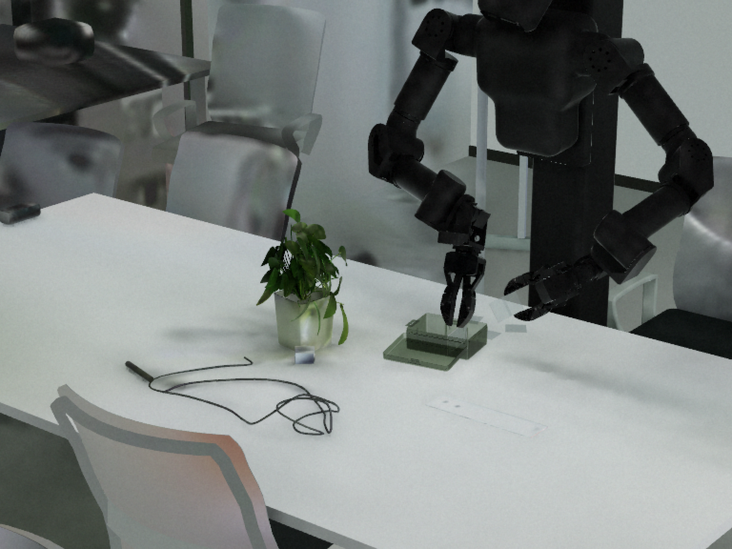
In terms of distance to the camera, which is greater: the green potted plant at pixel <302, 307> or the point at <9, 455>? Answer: The farther one is the point at <9, 455>.
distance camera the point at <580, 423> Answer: Its depth is about 3.44 m.
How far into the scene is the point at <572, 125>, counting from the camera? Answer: That's 3.90 m.
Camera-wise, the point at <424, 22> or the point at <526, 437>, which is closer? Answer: The point at <526, 437> is closer.
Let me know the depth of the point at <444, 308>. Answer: 3.78 m from the camera.
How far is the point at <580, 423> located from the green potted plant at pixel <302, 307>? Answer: Approximately 0.70 m.
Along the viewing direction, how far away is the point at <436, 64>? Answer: About 3.96 m.
